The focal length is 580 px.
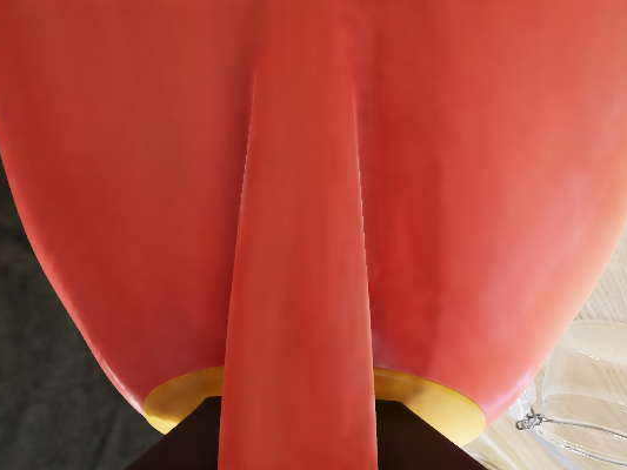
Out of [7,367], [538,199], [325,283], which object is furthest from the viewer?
[7,367]

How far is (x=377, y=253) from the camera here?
6.0 cm

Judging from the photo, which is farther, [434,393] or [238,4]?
[434,393]

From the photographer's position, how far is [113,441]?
0.567 meters

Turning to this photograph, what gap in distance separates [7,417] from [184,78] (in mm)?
540

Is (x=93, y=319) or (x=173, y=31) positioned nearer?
(x=173, y=31)

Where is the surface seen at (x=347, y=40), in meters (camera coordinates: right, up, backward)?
(0.003, 0.017, -0.051)

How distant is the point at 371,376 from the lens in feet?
0.153

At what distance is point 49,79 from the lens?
0.209 ft

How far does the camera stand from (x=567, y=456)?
0.756 meters

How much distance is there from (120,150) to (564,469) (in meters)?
0.912

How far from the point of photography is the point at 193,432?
0.069 metres

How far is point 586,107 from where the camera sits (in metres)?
0.064

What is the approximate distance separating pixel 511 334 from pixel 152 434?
1.955 ft

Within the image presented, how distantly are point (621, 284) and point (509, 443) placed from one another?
529 millimetres

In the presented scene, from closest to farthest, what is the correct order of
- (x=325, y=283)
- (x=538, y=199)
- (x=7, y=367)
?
(x=325, y=283) → (x=538, y=199) → (x=7, y=367)

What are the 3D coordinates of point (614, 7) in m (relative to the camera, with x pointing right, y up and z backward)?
(0.032, 0.024, -0.063)

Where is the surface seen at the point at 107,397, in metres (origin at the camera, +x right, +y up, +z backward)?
(-0.202, -0.160, -0.566)

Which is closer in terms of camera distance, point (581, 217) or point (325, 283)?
point (325, 283)

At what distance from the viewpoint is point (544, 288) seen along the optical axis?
7.3 cm

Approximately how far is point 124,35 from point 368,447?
0.145 ft

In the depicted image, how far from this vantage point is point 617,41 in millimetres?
64

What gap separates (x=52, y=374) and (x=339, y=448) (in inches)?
21.74
